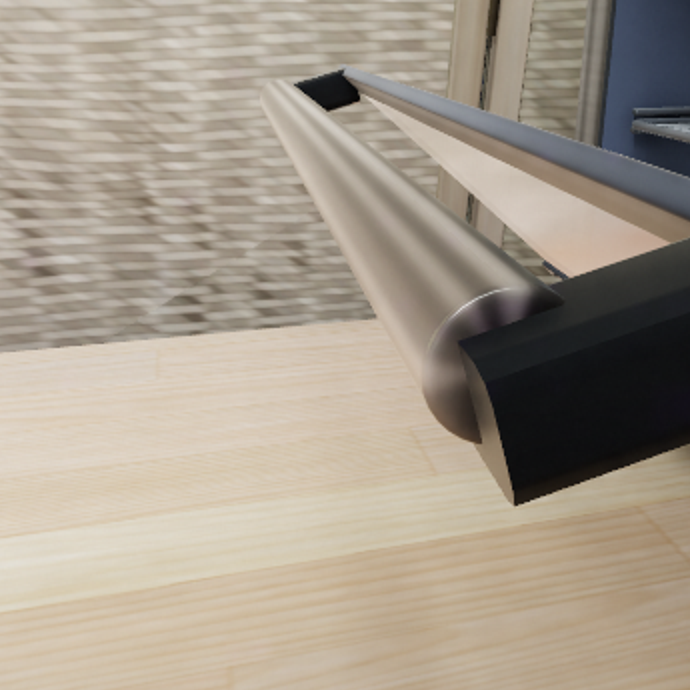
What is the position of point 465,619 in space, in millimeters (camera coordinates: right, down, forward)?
(34, 75, 215)

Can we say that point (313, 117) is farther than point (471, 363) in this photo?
Yes

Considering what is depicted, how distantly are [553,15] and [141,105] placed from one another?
0.223 meters

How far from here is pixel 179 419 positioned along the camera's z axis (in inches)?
12.75

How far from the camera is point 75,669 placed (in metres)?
0.203

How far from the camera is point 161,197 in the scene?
1.329ft

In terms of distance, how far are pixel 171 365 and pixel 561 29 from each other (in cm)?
27.1

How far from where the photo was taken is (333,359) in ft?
1.237

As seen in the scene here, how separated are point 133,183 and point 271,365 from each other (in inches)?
4.86

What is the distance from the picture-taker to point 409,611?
21.9 cm

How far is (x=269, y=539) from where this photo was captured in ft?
0.819

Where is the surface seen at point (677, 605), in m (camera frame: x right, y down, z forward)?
(0.094, 0.073, 0.218)

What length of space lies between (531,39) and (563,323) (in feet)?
1.260

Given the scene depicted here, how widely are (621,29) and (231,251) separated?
0.226m

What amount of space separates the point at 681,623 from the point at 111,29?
34.7cm

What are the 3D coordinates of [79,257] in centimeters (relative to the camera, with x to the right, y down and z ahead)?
(-14.0, -4.7, 40.9)

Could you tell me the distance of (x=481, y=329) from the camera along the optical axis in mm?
70

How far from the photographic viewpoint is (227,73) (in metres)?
0.387

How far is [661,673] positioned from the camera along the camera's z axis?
0.644ft
